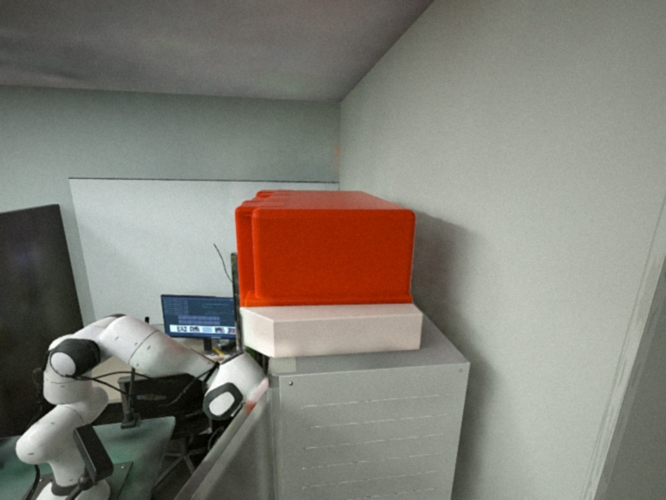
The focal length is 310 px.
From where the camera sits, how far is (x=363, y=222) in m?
0.751

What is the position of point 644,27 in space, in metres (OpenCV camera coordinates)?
(0.431, -0.308, 0.433)

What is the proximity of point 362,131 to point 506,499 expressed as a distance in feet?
5.876

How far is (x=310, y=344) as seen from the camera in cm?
72.7

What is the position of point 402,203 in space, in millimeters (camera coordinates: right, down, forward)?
(292, -194, 1310)

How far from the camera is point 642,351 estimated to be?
0.454 metres

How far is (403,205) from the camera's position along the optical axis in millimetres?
1301

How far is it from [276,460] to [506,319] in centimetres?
62.8

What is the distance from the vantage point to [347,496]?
0.768m

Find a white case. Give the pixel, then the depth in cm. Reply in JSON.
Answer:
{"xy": [287, 323], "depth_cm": 70.7}

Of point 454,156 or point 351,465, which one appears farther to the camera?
point 454,156

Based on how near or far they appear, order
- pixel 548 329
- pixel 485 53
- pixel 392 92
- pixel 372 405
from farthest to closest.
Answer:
pixel 392 92, pixel 485 53, pixel 372 405, pixel 548 329

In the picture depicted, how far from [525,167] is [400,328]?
1.449 feet

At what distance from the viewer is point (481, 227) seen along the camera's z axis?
797 mm

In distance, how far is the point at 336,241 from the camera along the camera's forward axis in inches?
29.78

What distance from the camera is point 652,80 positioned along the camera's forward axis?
42.5cm

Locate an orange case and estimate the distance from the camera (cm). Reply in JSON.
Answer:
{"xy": [370, 266], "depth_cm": 78.1}

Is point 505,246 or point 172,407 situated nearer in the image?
point 505,246

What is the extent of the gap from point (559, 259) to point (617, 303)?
119mm
